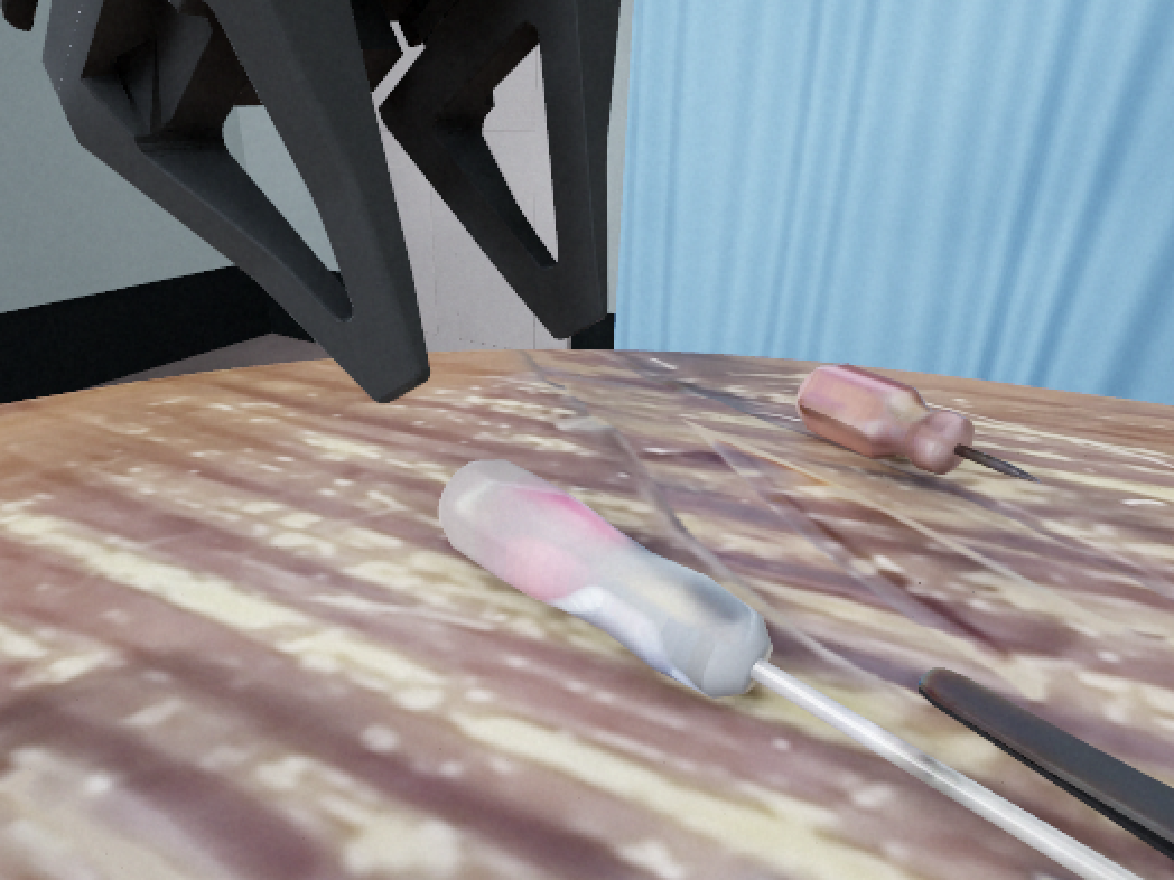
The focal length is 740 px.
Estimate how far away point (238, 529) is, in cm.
18.9
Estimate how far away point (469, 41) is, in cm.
15.8
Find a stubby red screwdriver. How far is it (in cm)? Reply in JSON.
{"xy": [848, 413], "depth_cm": 21.7}
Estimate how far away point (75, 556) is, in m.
0.18
